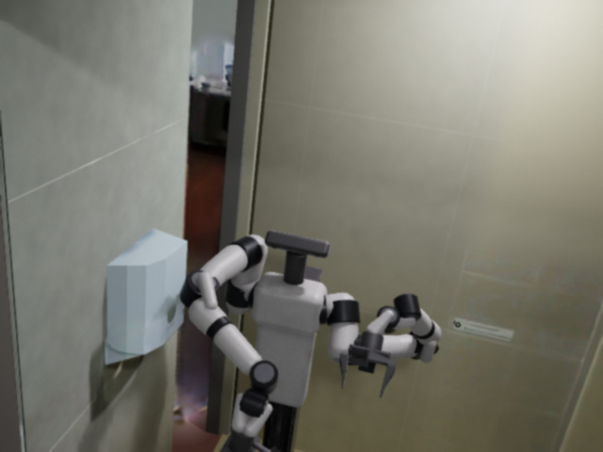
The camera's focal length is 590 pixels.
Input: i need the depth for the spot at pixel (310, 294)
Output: 1.64 m
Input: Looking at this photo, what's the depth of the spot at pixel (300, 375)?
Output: 1.76 m
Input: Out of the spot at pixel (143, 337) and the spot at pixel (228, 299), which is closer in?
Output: the spot at pixel (143, 337)
